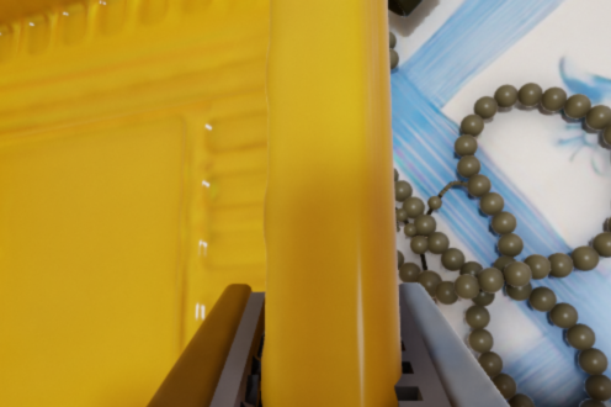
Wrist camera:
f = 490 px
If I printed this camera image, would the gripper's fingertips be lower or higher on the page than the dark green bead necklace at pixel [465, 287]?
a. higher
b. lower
b
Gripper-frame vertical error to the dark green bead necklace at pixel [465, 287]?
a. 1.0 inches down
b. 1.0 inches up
a
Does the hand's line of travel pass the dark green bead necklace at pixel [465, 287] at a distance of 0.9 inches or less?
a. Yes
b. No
b
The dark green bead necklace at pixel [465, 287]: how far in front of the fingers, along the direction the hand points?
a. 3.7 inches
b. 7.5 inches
a
